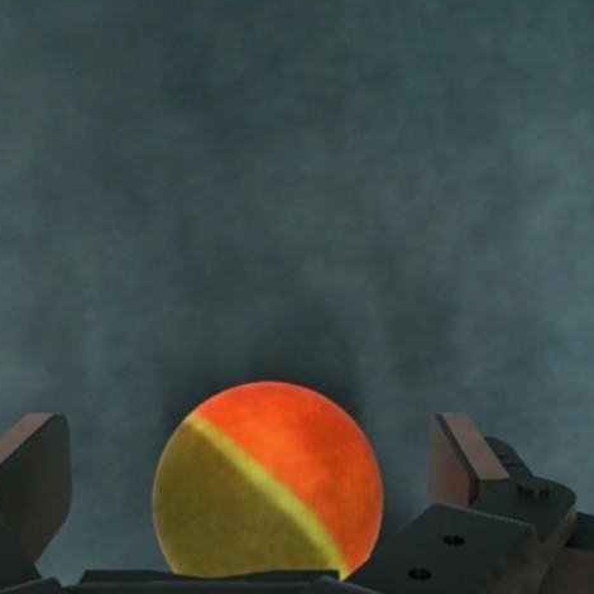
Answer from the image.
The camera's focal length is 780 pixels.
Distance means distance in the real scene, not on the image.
What's the spatial distance between the point at (550,266) and the point at (475,523)? Answer in a sentence. Answer: The distance of the point at (550,266) from the point at (475,523) is about 102 millimetres.
Tell me the distance from the viewpoint to the point at (99,435). Answer in a sentence. Answer: Relative to the camera, the point at (99,435) sits at a depth of 188 millimetres.
Depth to the point at (475,523), please. Answer in a sentence. Answer: The image puts the point at (475,523) at a depth of 92 millimetres.
What distance separates the point at (67,348) from the camera? Answer in a sentence. Answer: The camera sees the point at (67,348) at a depth of 185 millimetres.
The point at (570,386) is how far from the camera? Answer in a sentence. Answer: From the viewpoint of this photo, the point at (570,386) is 185 millimetres away.
